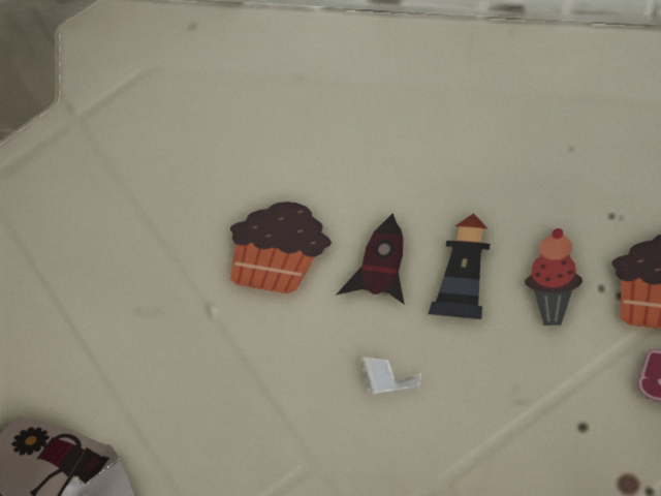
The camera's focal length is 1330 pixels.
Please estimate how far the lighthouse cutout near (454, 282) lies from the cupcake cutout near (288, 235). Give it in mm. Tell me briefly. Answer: Just about 85 mm.
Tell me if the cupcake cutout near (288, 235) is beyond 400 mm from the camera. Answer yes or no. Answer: Yes.
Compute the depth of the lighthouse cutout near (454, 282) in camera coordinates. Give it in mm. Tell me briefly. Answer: The depth is 617 mm.
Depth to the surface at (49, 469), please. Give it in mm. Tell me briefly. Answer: Its depth is about 608 mm.
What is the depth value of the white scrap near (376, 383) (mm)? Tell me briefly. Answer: 605 mm.
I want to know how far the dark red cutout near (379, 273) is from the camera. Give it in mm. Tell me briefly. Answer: I'd say 626 mm.
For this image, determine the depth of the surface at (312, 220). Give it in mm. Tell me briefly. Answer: 643 mm.
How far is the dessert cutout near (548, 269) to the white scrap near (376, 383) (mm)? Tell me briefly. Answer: Roughly 95 mm in a straight line.
